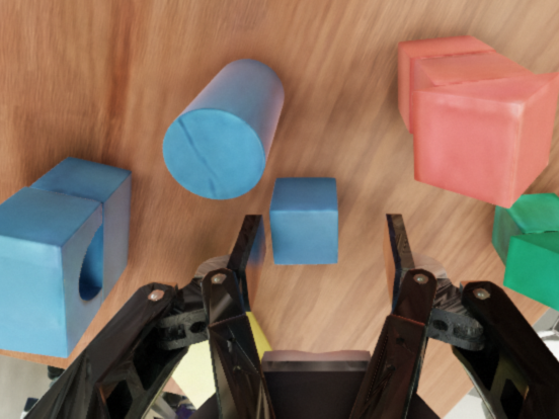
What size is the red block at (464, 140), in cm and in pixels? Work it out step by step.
Physical span ≈ 3.9 cm
Endpoints: (413, 142), (551, 139)
Span in pixels = sqrt((551 - 413)^2 + (142 - 139)^2) = 138 px
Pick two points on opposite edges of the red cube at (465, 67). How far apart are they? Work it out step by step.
Physical span ≈ 3.1 cm
Endpoints: (414, 74), (515, 62)
Span in pixels = sqrt((515 - 414)^2 + (74 - 62)^2) = 102 px
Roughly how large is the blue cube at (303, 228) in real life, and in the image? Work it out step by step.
Physical span ≈ 4.0 cm
Endpoints: (303, 177), (303, 264)
Span in pixels = 264 - 177 = 87 px
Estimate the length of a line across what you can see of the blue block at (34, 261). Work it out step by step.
Physical span ≈ 6.7 cm
Endpoints: (34, 188), (34, 353)
Span in pixels = 353 - 188 = 165 px
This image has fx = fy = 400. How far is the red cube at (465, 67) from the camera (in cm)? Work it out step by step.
Distance = focal length * physical span / span in pixels = 400 * 3.1 / 102 = 12.2 cm
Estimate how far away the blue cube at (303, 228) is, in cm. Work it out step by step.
Distance = focal length * physical span / span in pixels = 400 * 4.0 / 87 = 18.4 cm
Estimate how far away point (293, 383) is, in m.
0.104
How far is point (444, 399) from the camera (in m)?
0.279
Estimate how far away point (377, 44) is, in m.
0.161
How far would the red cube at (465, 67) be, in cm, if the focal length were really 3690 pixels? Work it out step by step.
Distance = focal length * physical span / span in pixels = 3690 * 3.1 / 102 = 112.1 cm
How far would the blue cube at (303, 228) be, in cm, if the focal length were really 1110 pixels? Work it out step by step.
Distance = focal length * physical span / span in pixels = 1110 * 4.0 / 87 = 51.0 cm
